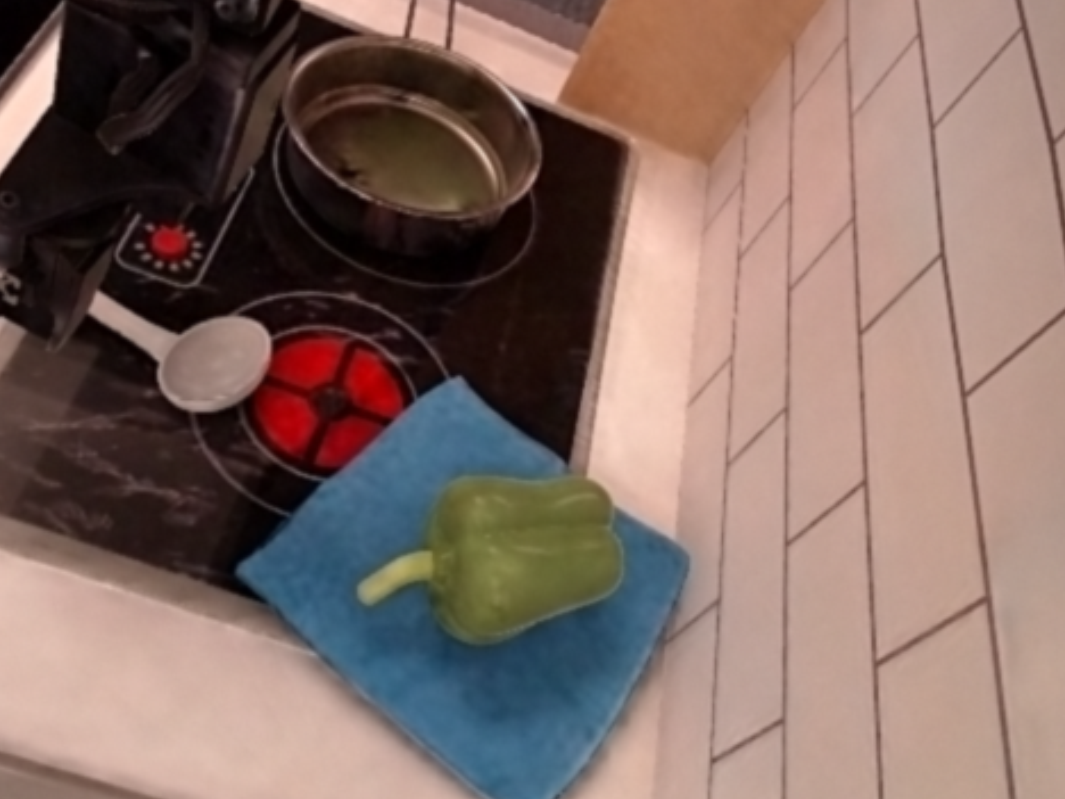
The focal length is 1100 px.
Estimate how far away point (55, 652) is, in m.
0.296
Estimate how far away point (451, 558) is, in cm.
30.5
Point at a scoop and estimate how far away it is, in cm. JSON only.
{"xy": [235, 367], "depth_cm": 35.7}
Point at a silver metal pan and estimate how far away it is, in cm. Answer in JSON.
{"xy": [413, 126], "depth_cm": 45.6}
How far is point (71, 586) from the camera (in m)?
0.308
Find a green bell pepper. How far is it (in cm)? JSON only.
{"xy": [513, 583], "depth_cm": 29.6}
